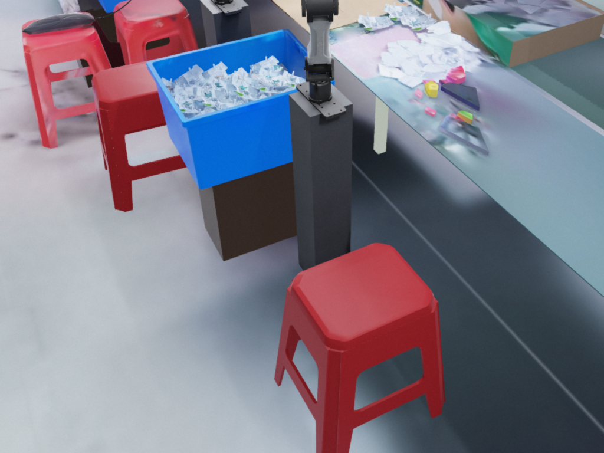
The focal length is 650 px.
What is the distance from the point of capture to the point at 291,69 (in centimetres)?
241.4

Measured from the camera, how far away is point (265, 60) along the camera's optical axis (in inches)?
94.00

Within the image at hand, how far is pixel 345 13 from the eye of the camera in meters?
2.307

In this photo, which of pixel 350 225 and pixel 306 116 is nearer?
pixel 306 116

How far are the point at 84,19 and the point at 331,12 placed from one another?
169.9 cm

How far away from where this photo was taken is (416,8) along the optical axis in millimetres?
2274

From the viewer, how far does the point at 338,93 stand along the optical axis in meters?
1.934

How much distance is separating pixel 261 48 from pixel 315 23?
2.490 feet

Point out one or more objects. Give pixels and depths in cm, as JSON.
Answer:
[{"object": "dark grey slab", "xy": [463, 96], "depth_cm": 186.5}, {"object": "blue crate", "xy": [218, 141], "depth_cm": 206.9}, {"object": "black bag", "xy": [69, 20], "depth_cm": 287.2}]

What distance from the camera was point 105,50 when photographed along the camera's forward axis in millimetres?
2980

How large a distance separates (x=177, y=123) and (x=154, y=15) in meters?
1.069

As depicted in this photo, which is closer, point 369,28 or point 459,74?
point 459,74

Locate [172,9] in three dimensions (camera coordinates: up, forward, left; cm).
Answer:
(99.3, 298.4, 59.3)

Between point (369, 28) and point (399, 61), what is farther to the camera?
point (369, 28)

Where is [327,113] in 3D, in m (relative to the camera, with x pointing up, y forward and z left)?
(0.320, 1.847, -0.073)

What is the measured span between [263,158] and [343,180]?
0.306 metres

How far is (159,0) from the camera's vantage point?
3.065m

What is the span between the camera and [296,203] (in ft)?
7.275
